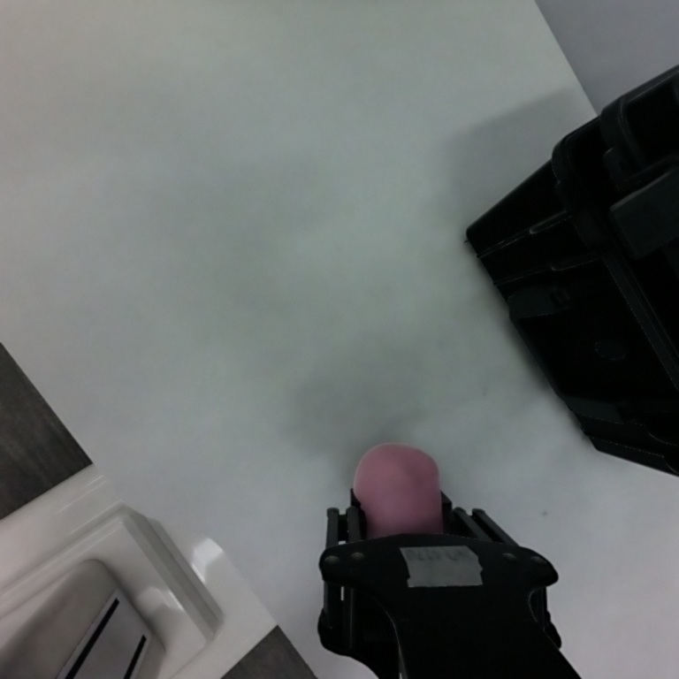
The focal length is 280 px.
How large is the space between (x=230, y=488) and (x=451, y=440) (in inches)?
6.91

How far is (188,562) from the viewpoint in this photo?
0.531 metres

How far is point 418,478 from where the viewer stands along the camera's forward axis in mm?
153

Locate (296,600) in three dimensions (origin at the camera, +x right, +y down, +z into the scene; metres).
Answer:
(-0.029, 0.179, 0.189)

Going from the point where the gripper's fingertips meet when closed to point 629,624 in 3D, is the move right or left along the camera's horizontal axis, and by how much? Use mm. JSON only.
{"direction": "right", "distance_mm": 245}

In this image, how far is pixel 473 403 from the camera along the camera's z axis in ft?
0.800

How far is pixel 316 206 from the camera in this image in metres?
0.222

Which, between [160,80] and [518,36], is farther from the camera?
[518,36]

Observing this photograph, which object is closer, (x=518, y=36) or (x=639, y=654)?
(x=639, y=654)

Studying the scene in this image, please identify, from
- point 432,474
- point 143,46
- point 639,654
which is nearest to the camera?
point 432,474

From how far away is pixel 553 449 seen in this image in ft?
0.864

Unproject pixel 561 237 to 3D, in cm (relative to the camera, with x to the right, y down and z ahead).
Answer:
(14.9, -6.8, 18.5)

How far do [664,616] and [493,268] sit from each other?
0.398 metres

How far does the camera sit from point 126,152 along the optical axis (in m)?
0.188

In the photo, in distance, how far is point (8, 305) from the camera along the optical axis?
16.2 cm

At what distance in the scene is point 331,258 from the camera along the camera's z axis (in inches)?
8.69

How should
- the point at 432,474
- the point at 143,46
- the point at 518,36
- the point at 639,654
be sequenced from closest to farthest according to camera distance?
the point at 432,474 < the point at 143,46 < the point at 639,654 < the point at 518,36

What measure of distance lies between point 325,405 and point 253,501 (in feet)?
0.263

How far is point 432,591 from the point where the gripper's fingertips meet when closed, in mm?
83

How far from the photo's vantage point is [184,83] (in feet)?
0.666

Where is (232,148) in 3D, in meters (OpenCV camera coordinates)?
(-0.080, -0.144, 0.208)

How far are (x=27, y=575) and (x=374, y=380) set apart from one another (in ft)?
2.243

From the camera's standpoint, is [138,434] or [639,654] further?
[639,654]

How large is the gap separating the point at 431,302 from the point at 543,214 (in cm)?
9.6

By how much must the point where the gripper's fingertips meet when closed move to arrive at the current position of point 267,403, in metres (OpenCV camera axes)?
(-0.087, -0.059, 0.023)

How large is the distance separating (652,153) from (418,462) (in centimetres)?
19.6

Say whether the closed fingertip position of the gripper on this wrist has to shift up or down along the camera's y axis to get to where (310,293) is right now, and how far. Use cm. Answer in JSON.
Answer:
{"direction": "up", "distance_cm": 13.9}
